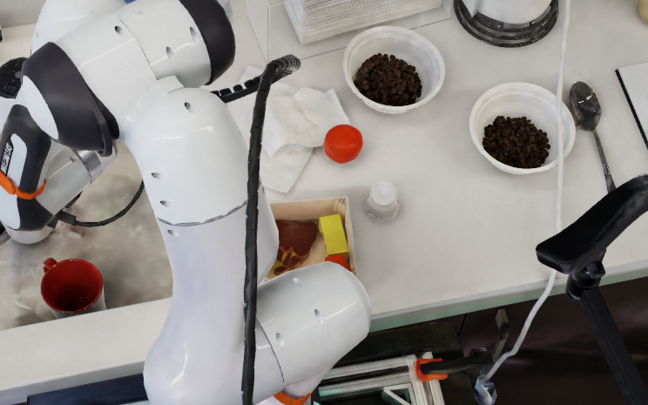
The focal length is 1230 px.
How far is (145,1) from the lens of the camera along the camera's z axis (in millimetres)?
1211

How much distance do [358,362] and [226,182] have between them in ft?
2.01

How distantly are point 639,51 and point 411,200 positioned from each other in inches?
18.08

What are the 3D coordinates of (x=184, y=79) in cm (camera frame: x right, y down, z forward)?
(-13.6, -12.0, 120.3)

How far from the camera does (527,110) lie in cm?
184.8

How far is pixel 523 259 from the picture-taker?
5.745 feet

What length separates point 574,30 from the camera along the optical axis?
6.391 ft

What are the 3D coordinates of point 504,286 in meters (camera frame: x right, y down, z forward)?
(0.253, 0.117, 1.730)

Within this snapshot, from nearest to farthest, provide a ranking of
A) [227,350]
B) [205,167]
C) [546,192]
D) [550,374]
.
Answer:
1. [205,167]
2. [227,350]
3. [546,192]
4. [550,374]

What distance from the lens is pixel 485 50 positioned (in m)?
1.92

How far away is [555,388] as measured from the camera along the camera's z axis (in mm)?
2237

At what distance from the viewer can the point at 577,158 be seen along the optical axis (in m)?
1.83

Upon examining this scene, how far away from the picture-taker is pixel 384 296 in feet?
5.63

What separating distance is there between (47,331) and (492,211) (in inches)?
25.53

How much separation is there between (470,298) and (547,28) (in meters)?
0.48

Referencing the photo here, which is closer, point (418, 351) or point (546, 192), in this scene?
point (418, 351)

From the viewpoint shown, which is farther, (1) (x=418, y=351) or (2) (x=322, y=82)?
(2) (x=322, y=82)
